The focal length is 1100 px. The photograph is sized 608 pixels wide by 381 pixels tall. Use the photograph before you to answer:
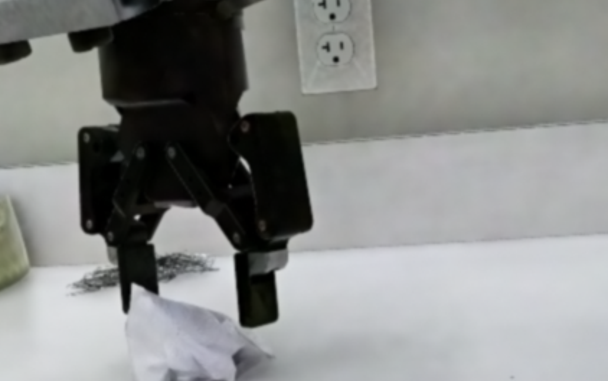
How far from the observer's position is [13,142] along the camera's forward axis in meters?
1.10

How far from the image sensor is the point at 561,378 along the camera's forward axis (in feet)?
1.78

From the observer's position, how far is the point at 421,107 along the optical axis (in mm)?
1022

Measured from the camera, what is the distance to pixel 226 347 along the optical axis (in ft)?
1.92

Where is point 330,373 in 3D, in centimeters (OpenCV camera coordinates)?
(1.5, 10.0, 59.2)

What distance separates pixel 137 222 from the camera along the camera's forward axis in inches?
23.85

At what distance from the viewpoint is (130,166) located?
1.869ft

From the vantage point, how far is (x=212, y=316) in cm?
58.7

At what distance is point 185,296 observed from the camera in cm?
85.4

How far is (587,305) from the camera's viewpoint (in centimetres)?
70.1
